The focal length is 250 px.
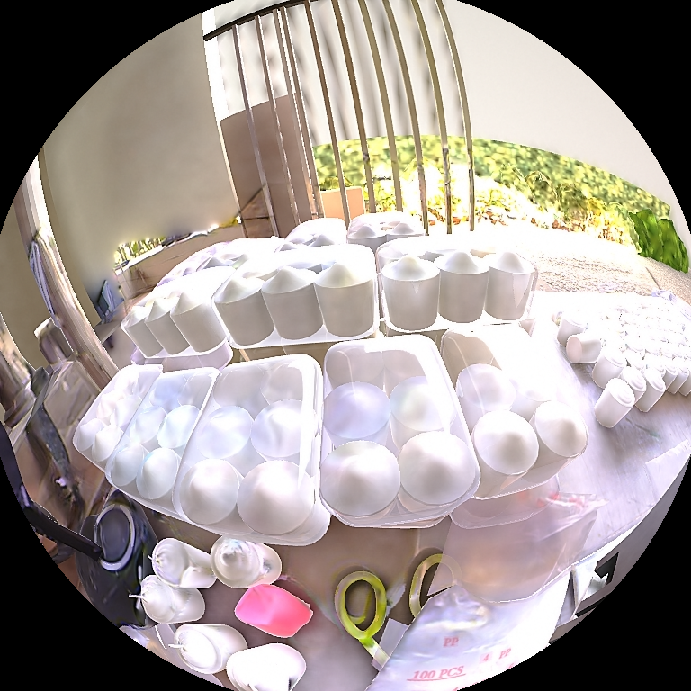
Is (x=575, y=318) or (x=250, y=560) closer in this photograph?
(x=250, y=560)

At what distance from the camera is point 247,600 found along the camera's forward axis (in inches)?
3.31

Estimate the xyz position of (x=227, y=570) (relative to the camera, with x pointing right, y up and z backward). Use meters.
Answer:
(-0.069, -0.131, -0.091)

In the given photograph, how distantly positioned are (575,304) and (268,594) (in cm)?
45.5

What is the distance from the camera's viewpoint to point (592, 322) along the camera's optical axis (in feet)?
0.690

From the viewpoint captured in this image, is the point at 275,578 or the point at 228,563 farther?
the point at 275,578

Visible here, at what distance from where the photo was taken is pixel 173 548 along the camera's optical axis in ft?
0.329

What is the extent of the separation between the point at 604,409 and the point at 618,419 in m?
0.022

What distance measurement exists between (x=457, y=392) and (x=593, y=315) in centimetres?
30.9

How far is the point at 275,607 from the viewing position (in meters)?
0.082

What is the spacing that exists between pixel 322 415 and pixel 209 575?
15.7 centimetres

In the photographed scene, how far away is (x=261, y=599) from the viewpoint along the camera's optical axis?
0.279 ft

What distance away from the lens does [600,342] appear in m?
0.188

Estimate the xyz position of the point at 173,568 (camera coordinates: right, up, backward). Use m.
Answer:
(-0.112, -0.145, -0.087)

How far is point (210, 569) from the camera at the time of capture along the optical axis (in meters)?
0.111

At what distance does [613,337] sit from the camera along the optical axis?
178 millimetres
